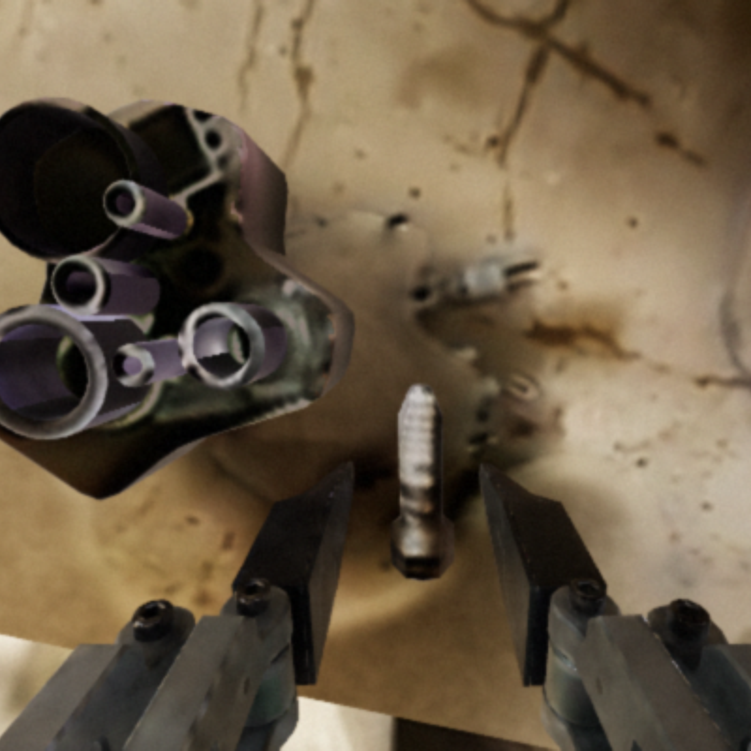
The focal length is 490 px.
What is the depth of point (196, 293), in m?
0.118
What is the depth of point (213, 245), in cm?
11.7
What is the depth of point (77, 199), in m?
0.116
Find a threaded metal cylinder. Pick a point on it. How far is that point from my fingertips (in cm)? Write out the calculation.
Where the fingertips would meet: at (416, 471), depth ≈ 13.9 cm
Threaded metal cylinder: at (417, 534), depth ≈ 13.3 cm
Ahead = object depth − fingertip depth = 13.3 − 13.9 = -0.6 cm
Right of the fingertips ≈ 0.0 cm
Down from the fingertips ≈ 1.5 cm
Distance = √(ahead² + right² + down²) = √((-0.6)² + 0.0² + 1.5²) = 1.6 cm
